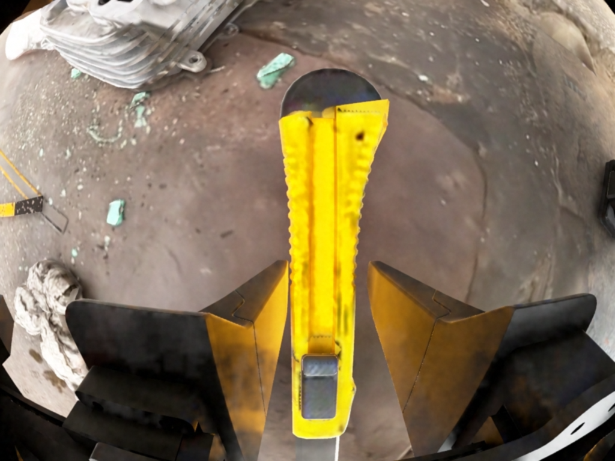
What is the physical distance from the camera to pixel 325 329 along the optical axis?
10.3 cm

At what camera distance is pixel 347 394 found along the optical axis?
101 millimetres

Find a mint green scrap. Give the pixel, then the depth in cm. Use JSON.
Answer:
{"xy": [274, 63], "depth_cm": 15.6}

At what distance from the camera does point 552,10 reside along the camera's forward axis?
0.140 meters

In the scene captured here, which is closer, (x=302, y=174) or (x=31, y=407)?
(x=31, y=407)

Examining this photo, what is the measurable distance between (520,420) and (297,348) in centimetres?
8.0

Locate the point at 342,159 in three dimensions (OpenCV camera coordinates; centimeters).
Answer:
(1.3, -2.5, 10.2)

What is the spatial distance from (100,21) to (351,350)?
199 millimetres

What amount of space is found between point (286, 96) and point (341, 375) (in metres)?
0.108

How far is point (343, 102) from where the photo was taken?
10.3 cm

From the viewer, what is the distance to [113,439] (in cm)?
3.1

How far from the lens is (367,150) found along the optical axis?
4.04 inches

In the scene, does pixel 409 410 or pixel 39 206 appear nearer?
pixel 409 410

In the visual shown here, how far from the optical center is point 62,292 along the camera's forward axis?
14.0 centimetres

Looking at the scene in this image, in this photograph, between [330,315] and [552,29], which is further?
[552,29]

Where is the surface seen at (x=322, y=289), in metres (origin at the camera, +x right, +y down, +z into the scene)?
(0.005, 0.021, 0.103)

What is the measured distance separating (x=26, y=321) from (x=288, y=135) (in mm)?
220

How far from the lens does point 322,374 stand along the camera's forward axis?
3.80 inches

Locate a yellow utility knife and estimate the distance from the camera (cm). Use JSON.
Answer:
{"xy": [340, 153], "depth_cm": 10.2}

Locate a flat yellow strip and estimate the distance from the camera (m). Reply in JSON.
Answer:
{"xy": [15, 209], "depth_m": 0.151}
